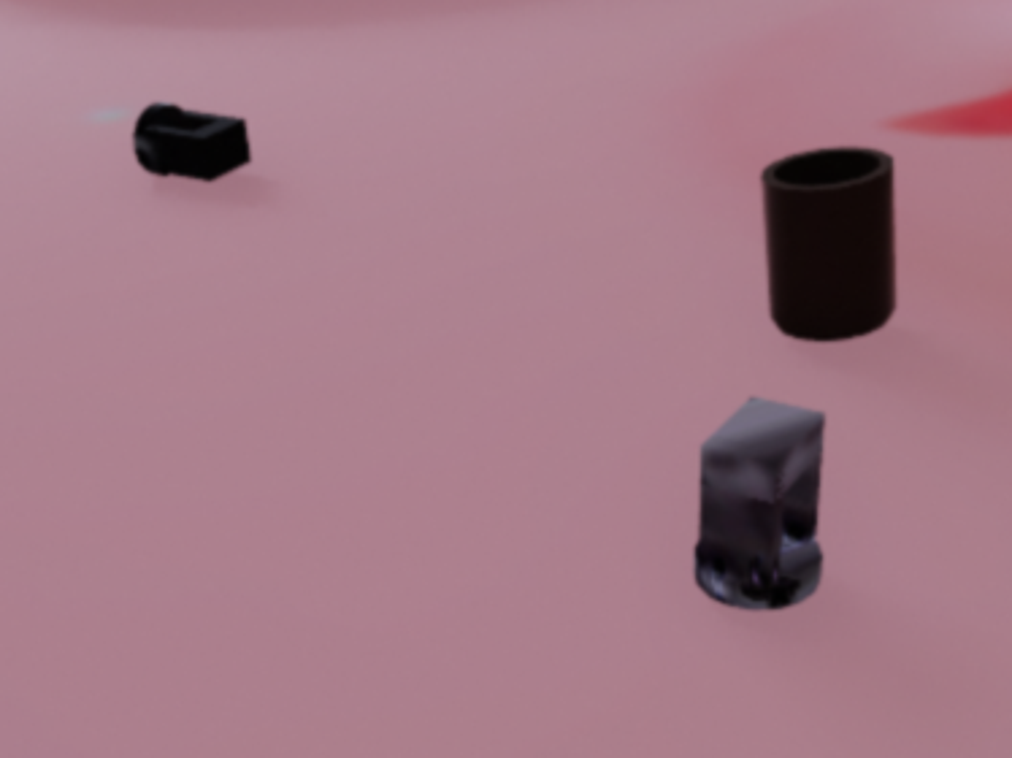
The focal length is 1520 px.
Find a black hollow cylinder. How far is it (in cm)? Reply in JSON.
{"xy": [845, 242], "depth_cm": 17.1}
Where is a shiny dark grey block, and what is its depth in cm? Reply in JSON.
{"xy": [748, 461], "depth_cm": 13.0}
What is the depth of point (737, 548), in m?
0.136
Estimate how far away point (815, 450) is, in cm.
13.6
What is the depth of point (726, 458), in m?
0.132
